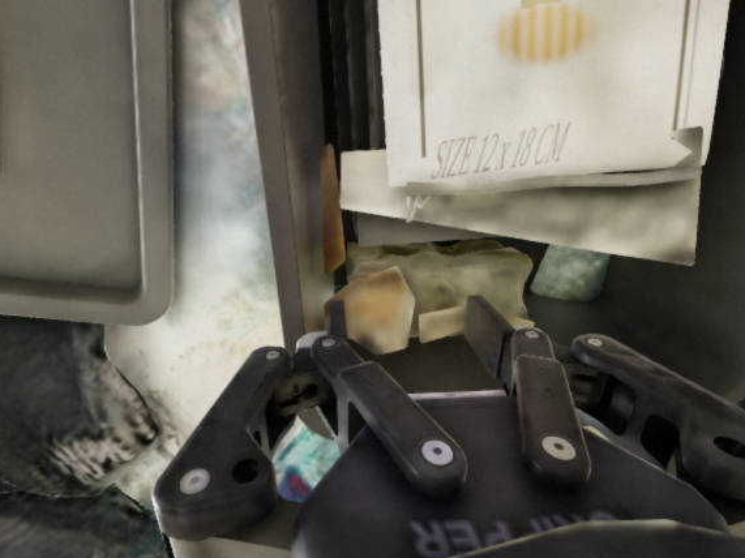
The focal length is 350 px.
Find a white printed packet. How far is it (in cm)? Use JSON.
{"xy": [598, 91], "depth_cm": 15.1}
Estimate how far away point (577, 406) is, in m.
0.12
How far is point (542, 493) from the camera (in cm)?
7.0
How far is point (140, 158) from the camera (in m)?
0.21
